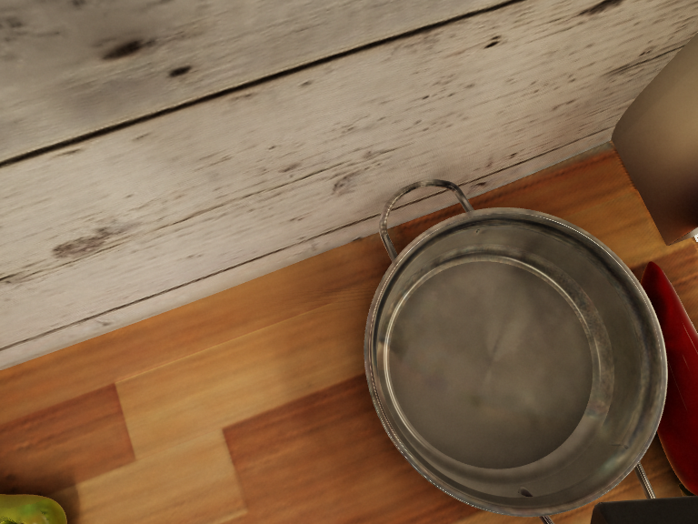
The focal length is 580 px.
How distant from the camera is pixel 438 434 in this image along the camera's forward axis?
21.0 centimetres

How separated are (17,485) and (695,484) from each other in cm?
23.0

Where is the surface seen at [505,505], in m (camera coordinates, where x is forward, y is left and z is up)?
(0.179, -0.048, -0.075)

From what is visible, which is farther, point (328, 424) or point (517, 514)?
point (328, 424)

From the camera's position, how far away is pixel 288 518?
0.665 ft

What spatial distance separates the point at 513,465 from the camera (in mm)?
209

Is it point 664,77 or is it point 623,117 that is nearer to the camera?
point 664,77

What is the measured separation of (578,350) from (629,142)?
88 millimetres

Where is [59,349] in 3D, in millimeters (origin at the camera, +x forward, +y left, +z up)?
(214, 106, -32)

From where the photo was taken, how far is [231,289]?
0.22 m

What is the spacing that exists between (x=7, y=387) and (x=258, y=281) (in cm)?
9.7

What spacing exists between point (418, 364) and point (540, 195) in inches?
3.41

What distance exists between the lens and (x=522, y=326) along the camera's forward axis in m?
0.22

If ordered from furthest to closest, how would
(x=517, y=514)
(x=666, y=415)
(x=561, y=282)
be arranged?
(x=561, y=282)
(x=666, y=415)
(x=517, y=514)

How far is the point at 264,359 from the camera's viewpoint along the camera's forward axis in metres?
0.22

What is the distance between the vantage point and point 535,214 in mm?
202

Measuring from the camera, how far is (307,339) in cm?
21.9
